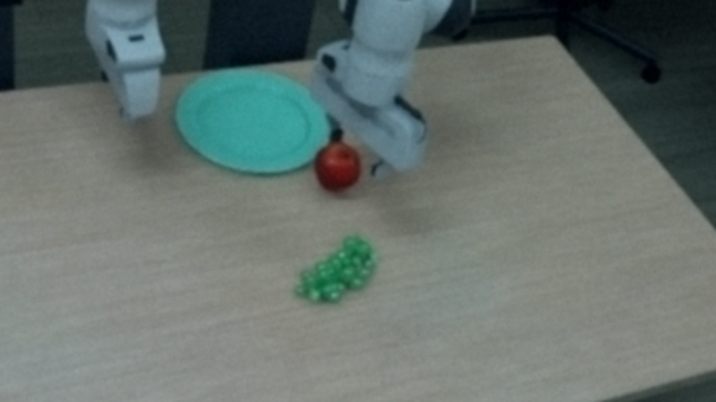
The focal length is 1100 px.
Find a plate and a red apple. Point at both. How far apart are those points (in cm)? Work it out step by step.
Plate: at (263, 138), depth ≈ 172.4 cm
Red apple: at (335, 175), depth ≈ 162.4 cm
Gap in the image plane ≈ 12.7 cm
Depth gap = 172.4 - 162.4 = 10.0 cm
Distance = sqrt(gap in the image plane^2 + depth gap^2) = sqrt(12.7^2 + 10.0^2) = 16.2 cm
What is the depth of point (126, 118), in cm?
153.9
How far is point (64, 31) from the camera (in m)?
2.93
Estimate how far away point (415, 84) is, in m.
1.91
